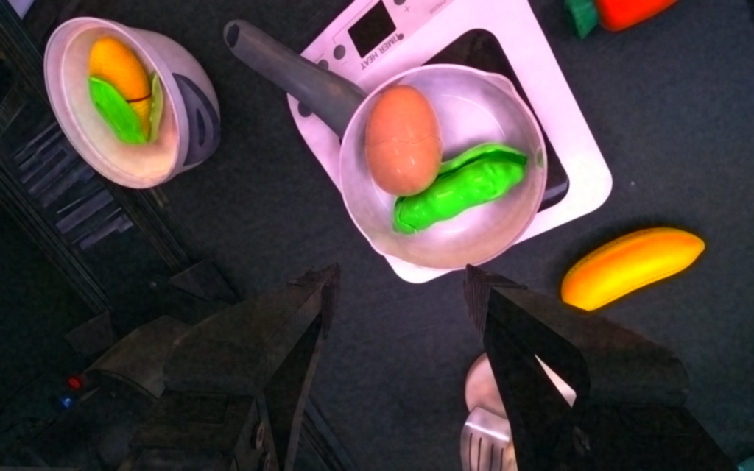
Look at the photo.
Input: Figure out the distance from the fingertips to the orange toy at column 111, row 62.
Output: 27.0cm
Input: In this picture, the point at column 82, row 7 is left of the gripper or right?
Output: left
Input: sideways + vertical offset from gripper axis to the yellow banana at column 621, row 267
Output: 14.3cm right, then 4.1cm down
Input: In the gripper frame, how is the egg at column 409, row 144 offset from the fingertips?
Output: 0.4cm right, then 3.9cm up, then 5.5cm forward
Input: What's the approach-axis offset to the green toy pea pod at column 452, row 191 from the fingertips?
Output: 6.4cm
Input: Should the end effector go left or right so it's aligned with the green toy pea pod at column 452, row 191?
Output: right
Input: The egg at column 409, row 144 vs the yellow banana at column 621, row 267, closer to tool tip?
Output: the egg
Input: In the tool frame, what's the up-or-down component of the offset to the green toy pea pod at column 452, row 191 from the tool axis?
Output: 1.1cm up
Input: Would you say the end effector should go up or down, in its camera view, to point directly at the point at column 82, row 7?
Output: up
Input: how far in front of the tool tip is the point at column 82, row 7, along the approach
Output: 21.7cm
